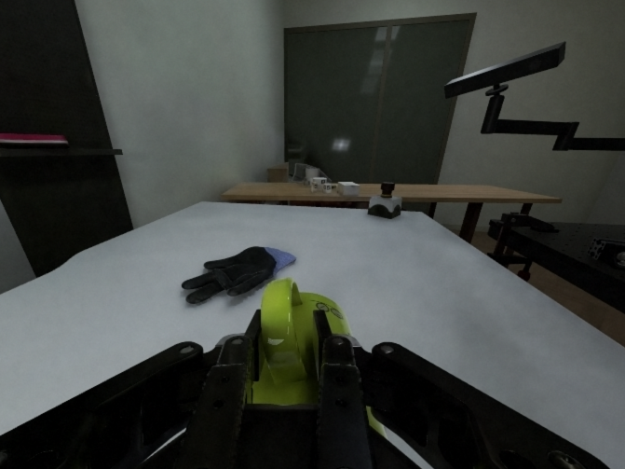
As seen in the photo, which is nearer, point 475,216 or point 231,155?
point 475,216

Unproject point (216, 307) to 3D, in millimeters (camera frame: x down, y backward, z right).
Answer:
(95, -290, -127)

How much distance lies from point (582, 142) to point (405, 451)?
0.763m

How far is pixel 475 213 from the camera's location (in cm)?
145.6

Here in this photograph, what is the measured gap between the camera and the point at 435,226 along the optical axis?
26.47 inches

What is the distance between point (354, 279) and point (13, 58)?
0.928 m

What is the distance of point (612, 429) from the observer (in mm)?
188

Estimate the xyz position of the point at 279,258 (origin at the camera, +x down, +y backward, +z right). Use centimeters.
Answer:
(4.4, -40.7, -6.1)

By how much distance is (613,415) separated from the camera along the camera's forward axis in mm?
198

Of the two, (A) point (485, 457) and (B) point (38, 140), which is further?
(B) point (38, 140)

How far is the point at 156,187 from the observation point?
3.186 ft

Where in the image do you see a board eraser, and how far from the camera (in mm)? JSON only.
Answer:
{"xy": [48, 144], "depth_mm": 545}

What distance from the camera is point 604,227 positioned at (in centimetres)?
58.0

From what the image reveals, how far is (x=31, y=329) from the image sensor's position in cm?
23.4

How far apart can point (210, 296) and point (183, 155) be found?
1.084 metres

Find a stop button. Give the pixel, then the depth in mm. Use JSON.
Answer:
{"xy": [379, 206], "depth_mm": 732}

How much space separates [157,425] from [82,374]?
20.2 cm

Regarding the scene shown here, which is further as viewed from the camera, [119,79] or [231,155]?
[231,155]

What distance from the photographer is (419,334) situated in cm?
26.9
